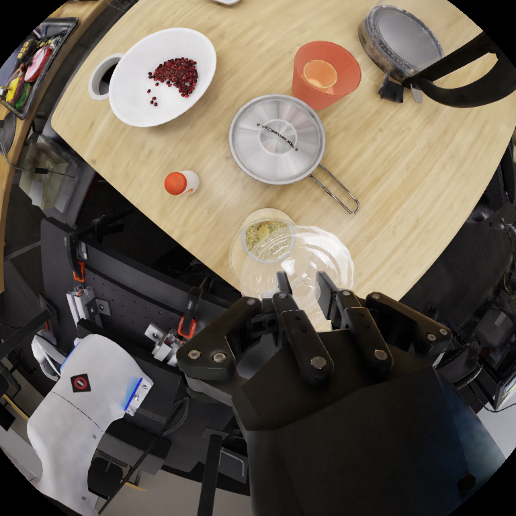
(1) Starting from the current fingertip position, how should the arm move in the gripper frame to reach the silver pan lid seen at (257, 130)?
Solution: I'd say 34 mm to the left, 142 mm up and 120 mm forward.
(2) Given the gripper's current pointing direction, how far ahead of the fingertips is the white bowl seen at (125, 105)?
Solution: Around 121 mm forward.
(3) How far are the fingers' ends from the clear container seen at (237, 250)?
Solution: That's about 115 mm.
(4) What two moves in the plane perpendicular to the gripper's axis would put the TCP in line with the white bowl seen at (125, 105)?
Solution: In the tool frame, pointing the fingers straight at the white bowl seen at (125, 105) calls for a shift of 218 mm to the left and 204 mm up.
